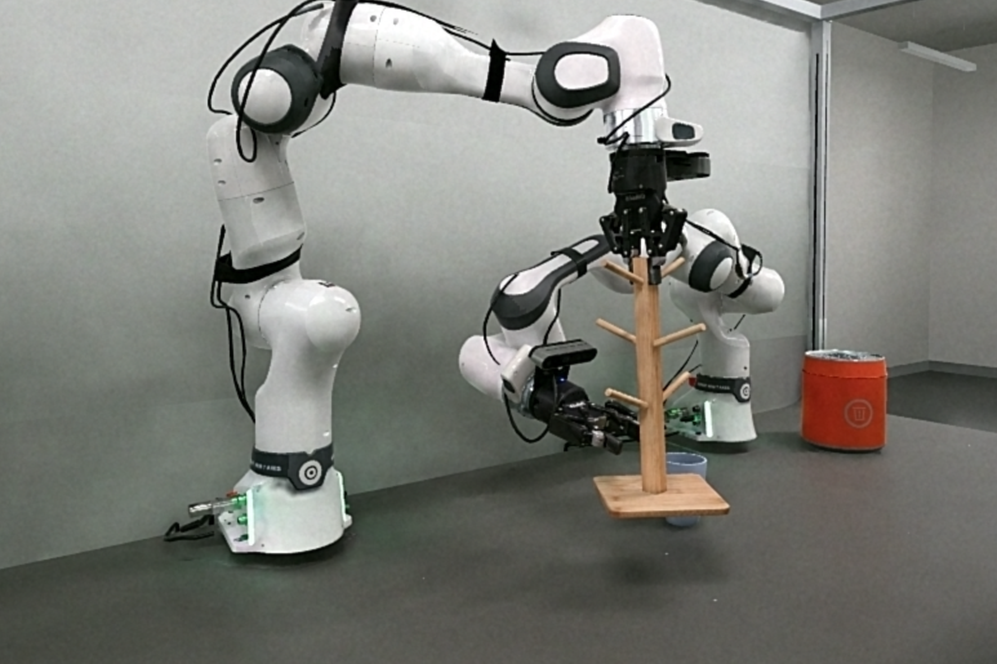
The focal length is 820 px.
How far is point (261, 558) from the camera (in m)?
1.195
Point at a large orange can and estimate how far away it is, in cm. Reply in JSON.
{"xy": [828, 386], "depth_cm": 183.2}
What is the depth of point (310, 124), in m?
1.129
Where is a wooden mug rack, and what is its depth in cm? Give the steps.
Pixel: (650, 489)
Edge pixels: (655, 285), (662, 516)
Apparent size = sqrt((662 - 655)^2 + (516 - 285)^2) = 231 px
True size: about 30.5 cm
Depth = focal length * true size / apparent size = 820 * 30.5 / 231 = 108.3 cm
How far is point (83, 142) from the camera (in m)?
1.235
